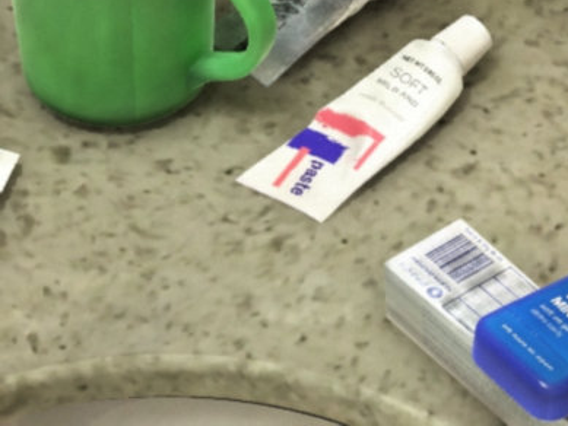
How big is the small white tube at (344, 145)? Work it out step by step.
Actual size: about 8.3 cm
Opposite edges: (280, 199), (454, 55)
Size in pixels = sqrt((454 - 280)^2 + (199 - 55)^2) = 226 px
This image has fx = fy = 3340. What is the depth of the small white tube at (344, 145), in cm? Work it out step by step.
Distance from the camera = focal length * actual size / size in pixels = 3340 * 8.3 / 226 = 122.7 cm
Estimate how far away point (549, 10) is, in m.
1.24
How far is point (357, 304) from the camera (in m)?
1.13
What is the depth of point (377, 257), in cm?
114.7
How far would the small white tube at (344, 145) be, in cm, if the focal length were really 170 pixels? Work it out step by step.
Distance from the camera = focal length * actual size / size in pixels = 170 * 8.3 / 226 = 6.2 cm
